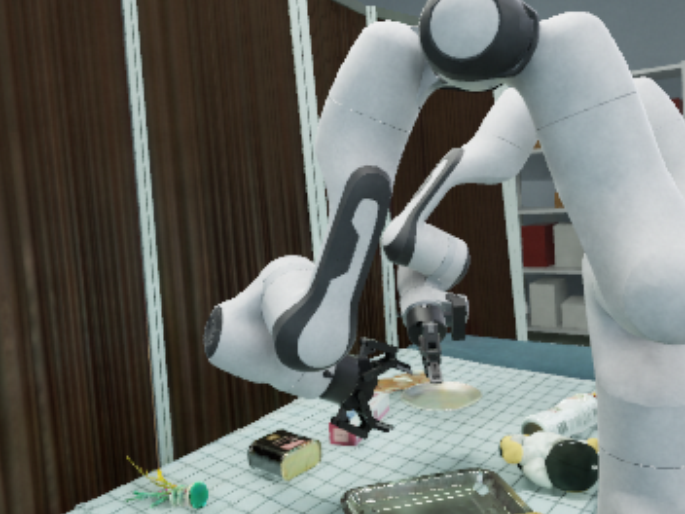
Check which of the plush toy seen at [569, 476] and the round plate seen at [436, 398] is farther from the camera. It's the round plate.
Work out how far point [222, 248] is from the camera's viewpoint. 134.0 cm, roughly.
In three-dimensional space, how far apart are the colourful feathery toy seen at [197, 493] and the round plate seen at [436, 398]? 41.0 cm or so.
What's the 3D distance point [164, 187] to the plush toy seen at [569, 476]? Looks like 90.5 cm.
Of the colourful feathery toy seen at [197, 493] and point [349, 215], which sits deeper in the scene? Looks like the colourful feathery toy seen at [197, 493].
